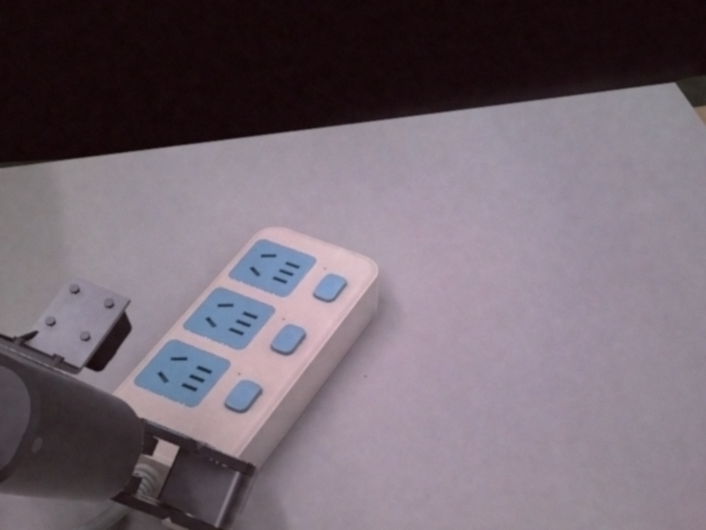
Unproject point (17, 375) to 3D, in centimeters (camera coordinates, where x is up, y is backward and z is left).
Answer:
(-3.5, -46.3, 10.6)

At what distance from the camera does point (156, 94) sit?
6.015 feet

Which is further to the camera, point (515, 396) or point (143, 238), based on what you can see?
point (143, 238)

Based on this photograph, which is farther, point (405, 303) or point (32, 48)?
point (32, 48)

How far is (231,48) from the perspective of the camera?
182.9 centimetres

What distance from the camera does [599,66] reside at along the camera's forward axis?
1.975 meters

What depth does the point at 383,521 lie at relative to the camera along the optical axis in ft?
2.111

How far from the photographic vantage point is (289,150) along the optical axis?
846 mm

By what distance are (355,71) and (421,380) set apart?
1211 millimetres

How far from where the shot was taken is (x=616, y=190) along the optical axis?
0.824m

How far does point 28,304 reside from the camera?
74.4cm

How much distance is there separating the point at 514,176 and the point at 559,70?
1.168 metres

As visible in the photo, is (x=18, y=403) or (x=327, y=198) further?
(x=327, y=198)

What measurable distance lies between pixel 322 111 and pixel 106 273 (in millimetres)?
1169

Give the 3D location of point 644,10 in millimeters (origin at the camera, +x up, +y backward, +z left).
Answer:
(335, -1925, -384)

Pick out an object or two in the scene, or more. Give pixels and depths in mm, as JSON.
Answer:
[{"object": "white power strip", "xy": [284, 318], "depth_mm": 697}]

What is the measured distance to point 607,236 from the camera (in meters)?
0.793

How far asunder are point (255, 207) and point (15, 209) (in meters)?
0.131
